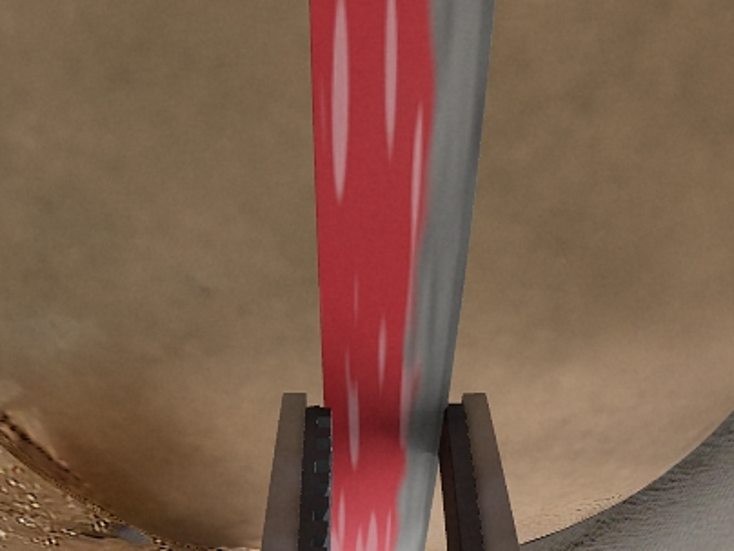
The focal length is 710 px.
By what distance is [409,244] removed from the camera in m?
0.086

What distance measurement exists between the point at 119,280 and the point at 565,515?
0.115 meters

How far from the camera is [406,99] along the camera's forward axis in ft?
0.243

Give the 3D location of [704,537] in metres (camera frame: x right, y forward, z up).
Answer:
(0.094, 0.171, -0.070)

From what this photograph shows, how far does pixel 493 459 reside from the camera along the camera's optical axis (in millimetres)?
96

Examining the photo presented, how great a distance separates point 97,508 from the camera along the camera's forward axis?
0.155 meters

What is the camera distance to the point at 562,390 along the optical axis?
0.125 meters

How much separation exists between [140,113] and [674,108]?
0.074m

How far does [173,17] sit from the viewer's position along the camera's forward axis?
0.277ft

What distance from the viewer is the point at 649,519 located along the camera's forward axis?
0.190 meters

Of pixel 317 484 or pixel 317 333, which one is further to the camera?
pixel 317 333

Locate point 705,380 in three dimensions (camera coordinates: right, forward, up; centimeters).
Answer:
(6.8, 12.9, -2.0)

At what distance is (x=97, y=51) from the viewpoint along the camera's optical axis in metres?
0.087

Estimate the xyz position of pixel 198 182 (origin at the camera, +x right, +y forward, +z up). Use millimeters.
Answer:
(-23, 97, 13)

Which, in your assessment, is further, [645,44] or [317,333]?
[317,333]

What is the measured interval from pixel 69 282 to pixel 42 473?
65 millimetres

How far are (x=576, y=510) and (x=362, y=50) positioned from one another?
126mm

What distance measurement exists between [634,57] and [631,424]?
3.03 inches

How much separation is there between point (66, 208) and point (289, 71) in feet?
0.132

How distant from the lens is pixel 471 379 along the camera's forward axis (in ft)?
0.399
